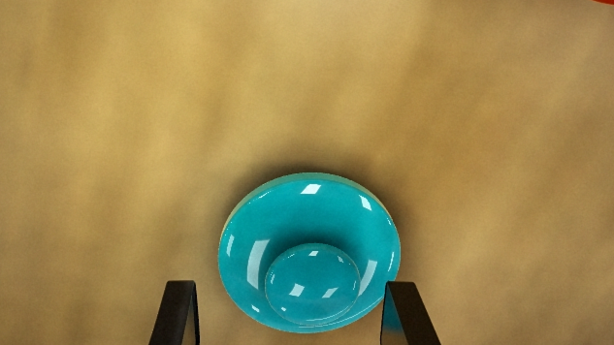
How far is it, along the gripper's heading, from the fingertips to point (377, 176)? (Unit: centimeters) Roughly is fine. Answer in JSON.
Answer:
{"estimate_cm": 3}
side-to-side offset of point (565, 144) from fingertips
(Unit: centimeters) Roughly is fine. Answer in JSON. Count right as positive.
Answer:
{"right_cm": 8}
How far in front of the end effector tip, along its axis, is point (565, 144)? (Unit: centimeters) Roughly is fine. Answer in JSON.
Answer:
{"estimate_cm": 3}
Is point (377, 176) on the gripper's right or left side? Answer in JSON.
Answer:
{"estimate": "right"}
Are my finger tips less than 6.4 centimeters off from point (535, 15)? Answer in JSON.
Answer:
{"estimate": false}
